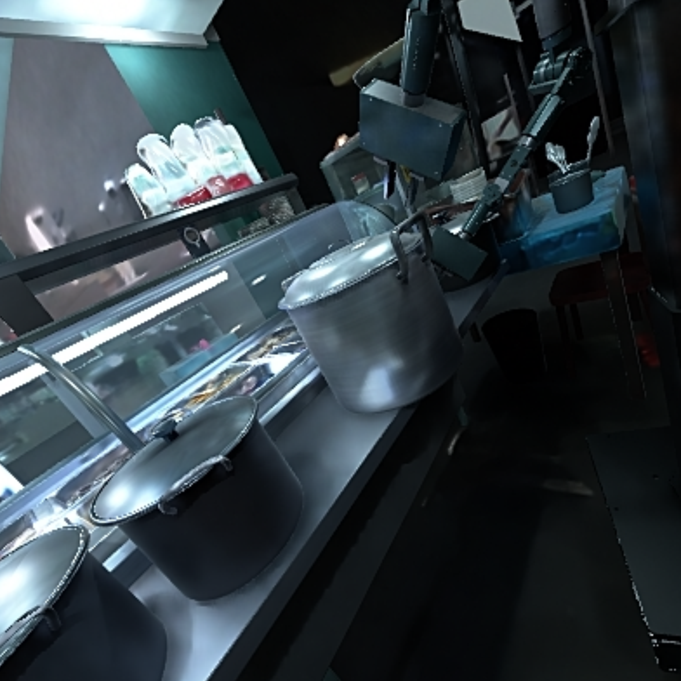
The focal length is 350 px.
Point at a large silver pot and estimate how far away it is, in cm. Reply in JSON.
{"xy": [395, 329], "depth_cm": 69.2}
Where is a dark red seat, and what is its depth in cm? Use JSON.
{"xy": [584, 285], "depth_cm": 158.0}
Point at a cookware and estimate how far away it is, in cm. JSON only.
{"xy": [214, 423], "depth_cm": 56.1}
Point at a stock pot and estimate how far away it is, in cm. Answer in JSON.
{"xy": [99, 650], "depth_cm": 39.5}
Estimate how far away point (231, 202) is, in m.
1.35
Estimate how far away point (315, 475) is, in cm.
68.9
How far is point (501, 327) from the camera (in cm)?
182.7
